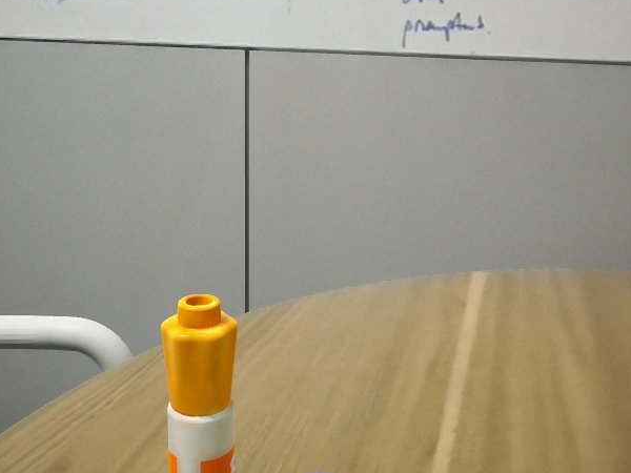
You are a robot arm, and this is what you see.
dist the surface at (325, 139) to the surface at (522, 463): 30.7 inches.
the surface at (522, 463) distance from viewpoint: 15.0 inches.
measured distance the surface at (496, 139) to the surface at (201, 148): 18.4 inches.
point-to-point distance the surface at (442, 29)–the surface at (16, 55): 28.9 inches.
the surface at (16, 55) vs the surface at (496, 139) depth delta: 10.0 inches.
range to the surface at (201, 148): 46.8 inches.
the surface at (442, 29) distance from lens: 39.6 inches.
the surface at (325, 139) range from camera: 43.7 inches.
